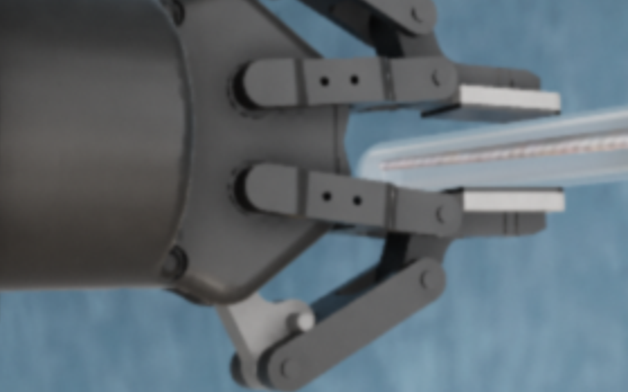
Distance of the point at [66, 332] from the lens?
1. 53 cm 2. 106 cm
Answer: 1
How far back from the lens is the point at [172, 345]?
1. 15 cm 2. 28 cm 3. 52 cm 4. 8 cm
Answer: 3
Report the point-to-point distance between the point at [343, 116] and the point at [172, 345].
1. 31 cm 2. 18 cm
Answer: 2
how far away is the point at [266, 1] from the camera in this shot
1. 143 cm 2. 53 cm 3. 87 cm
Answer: 2
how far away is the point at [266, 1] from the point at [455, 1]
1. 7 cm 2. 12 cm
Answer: 1
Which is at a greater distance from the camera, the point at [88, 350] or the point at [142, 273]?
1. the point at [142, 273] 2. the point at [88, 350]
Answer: 2
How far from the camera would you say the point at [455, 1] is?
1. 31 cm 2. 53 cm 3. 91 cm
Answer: 2
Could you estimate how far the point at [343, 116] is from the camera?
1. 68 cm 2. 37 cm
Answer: 2
